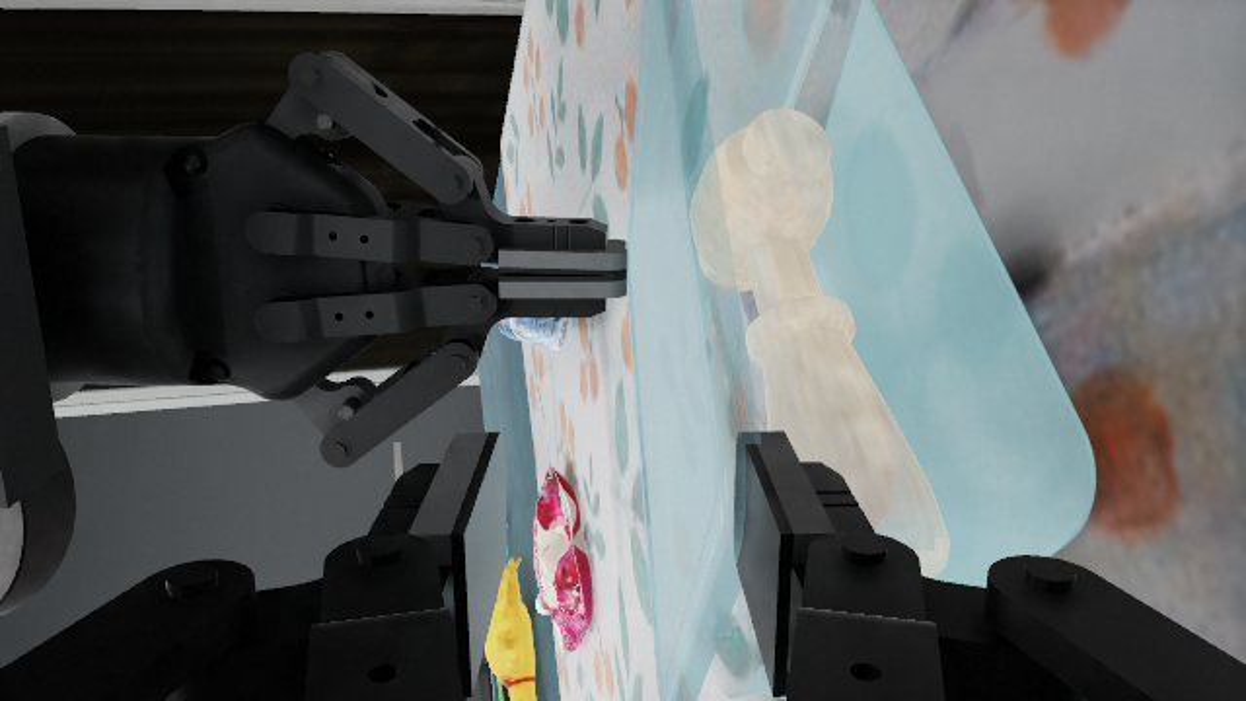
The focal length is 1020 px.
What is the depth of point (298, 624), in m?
0.108
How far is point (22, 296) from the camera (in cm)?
25.5
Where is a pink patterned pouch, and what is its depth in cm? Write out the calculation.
Pixel: (557, 522)
Opposite edges: (545, 473), (576, 648)
Size in pixels = sqrt((576 - 545)^2 + (648 - 473)^2) = 178 px
Physical size ≈ 10.6 cm
Depth = focal length * physical size / size in pixels = 1020 * 10.6 / 178 = 60.7 cm
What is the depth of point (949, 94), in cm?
19.3
